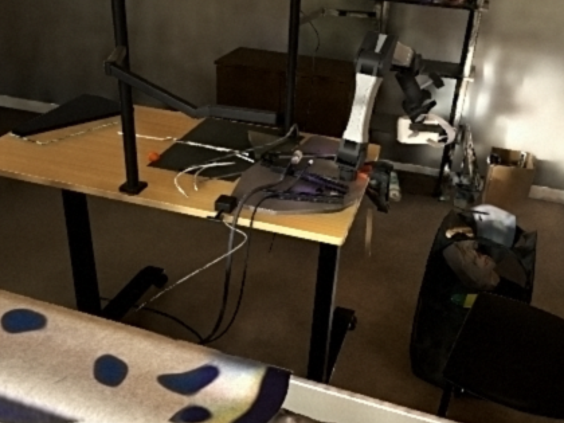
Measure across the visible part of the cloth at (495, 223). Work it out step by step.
Actual size ≈ 15.9 cm
Edges: (474, 216), (515, 231)
Size in pixels = √((515 − 474)² + (231 − 216)²) = 44 px
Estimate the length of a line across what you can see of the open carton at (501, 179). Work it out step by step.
Actual size ≈ 26.4 cm
Edges: (485, 176), (531, 185)
Size in pixels = √((531 − 485)² + (185 − 176)²) = 47 px
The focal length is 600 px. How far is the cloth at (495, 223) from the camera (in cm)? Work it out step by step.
Distance = focal length × actual size / size in pixels = 600 × 15.9 / 44 = 216.8 cm
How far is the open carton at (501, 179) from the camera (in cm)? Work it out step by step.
Distance = focal length × actual size / size in pixels = 600 × 26.4 / 47 = 337.0 cm
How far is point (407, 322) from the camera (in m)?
2.563
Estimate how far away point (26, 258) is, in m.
2.829
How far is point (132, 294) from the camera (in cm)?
247.3
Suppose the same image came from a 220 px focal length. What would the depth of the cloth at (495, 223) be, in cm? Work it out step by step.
Distance = focal length × actual size / size in pixels = 220 × 15.9 / 44 = 79.5 cm
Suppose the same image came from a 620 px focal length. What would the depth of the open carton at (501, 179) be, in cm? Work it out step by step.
Distance = focal length × actual size / size in pixels = 620 × 26.4 / 47 = 348.3 cm
